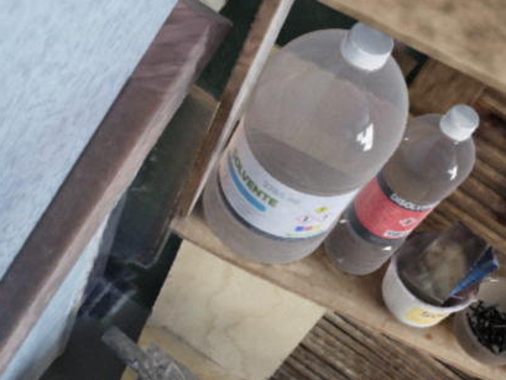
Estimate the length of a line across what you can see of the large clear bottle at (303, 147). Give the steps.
Actual size ≈ 13.9 cm
Opposite edges: (245, 112), (364, 185)
Apparent size = √((364 - 245)² + (185 - 112)²) = 140 px
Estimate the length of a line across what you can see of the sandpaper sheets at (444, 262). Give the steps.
Actual size ≈ 5.0 cm
Opposite edges: (428, 246), (462, 279)
Apparent size = √((462 - 428)² + (279 - 246)²) = 47 px
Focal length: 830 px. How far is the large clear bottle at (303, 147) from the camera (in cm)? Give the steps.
Distance from the camera = focal length · actual size / apparent size = 830 · 13.9 / 140 = 82.4 cm
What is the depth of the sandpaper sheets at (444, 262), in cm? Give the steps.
Distance from the camera = focal length · actual size / apparent size = 830 · 5.0 / 47 = 88.3 cm
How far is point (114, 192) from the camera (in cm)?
85.1
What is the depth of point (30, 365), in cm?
131.0
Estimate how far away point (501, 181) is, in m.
1.046
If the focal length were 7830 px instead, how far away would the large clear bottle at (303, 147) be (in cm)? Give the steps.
Distance from the camera = focal length · actual size / apparent size = 7830 · 13.9 / 140 = 777.4 cm
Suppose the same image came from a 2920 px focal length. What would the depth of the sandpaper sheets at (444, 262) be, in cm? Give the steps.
Distance from the camera = focal length · actual size / apparent size = 2920 · 5.0 / 47 = 310.6 cm
